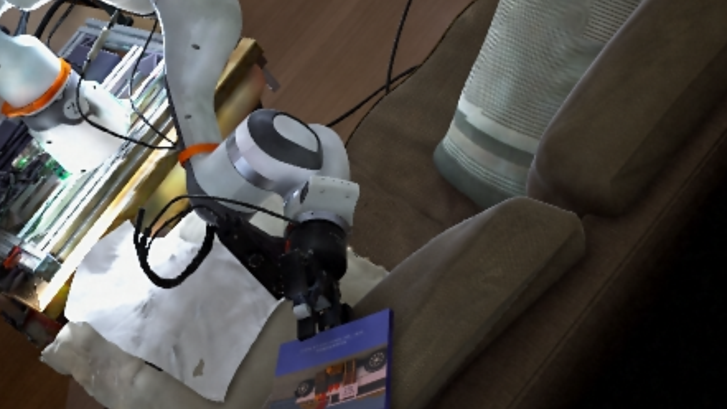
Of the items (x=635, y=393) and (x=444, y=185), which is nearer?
(x=635, y=393)

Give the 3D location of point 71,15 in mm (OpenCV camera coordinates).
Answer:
(-633, -410, 2500)

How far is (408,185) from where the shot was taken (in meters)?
2.019

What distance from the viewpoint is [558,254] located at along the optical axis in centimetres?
128.0

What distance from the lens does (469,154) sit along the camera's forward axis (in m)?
1.851

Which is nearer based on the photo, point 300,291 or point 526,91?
point 300,291

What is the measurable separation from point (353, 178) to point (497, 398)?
873 mm

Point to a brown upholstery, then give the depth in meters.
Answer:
(497,277), 1.259 meters

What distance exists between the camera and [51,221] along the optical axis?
6.549 ft

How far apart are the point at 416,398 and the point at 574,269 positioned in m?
0.249

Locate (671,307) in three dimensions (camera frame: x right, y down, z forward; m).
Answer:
(0.380, 0.127, 1.398)

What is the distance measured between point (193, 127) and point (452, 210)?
1.813 feet

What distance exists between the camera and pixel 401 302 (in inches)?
53.34

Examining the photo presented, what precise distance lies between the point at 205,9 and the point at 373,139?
0.657 m

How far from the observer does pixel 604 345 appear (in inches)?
52.67

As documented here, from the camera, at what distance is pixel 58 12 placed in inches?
100.10

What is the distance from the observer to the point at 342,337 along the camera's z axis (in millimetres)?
1336
